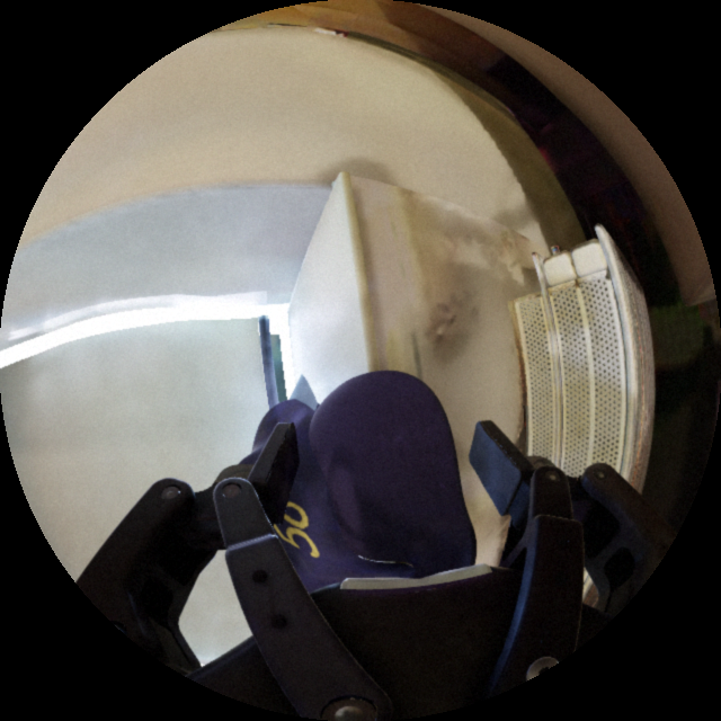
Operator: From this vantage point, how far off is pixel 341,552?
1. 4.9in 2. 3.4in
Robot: 1
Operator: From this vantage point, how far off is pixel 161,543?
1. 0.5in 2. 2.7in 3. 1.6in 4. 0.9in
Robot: 3
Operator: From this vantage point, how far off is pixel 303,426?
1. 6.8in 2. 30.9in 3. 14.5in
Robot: 1
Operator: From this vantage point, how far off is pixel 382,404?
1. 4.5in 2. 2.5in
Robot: 1
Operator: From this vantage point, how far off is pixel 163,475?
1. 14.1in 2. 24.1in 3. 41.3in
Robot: 1
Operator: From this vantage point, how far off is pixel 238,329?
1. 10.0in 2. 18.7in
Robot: 2
